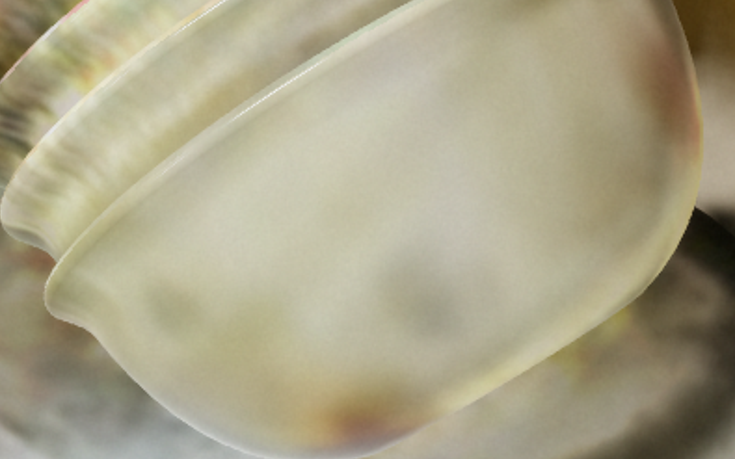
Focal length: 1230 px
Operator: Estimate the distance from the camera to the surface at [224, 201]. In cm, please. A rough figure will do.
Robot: 16 cm.
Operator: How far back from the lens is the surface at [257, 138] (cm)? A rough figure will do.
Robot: 15 cm.
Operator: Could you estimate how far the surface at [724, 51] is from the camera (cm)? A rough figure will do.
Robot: 20 cm.
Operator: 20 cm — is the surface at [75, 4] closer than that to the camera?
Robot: Yes.
